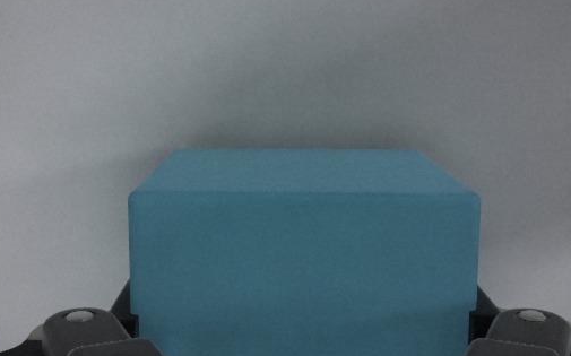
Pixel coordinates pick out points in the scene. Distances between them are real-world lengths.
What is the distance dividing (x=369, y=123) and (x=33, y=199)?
8.7 cm

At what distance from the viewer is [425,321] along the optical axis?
0.450 feet

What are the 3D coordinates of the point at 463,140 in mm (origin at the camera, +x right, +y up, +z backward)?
(44, 9, -199)

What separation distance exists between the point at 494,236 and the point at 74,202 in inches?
4.22

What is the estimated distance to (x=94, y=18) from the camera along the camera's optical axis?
0.633ft

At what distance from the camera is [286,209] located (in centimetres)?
13.4

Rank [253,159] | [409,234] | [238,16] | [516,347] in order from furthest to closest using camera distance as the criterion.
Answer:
[238,16] → [253,159] → [409,234] → [516,347]

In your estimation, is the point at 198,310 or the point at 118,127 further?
the point at 118,127

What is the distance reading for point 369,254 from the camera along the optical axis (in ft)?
0.44

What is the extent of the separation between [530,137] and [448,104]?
22mm

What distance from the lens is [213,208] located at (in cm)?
13.4

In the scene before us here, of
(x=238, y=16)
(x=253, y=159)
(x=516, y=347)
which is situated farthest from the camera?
(x=238, y=16)

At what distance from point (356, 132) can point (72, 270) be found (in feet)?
0.27

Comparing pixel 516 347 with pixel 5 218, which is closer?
pixel 516 347

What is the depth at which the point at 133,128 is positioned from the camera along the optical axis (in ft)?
0.65

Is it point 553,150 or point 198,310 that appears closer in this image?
point 198,310

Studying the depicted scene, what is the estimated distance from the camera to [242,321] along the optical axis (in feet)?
0.45

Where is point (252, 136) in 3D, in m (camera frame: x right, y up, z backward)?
(-0.008, 0.010, -0.198)

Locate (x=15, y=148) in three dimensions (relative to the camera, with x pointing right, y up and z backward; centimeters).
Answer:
(-6.8, 0.7, -19.8)

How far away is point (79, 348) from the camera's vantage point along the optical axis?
0.10m

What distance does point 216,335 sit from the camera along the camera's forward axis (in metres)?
0.14

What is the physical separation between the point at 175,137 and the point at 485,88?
0.255 ft

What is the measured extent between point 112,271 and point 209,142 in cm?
4.2
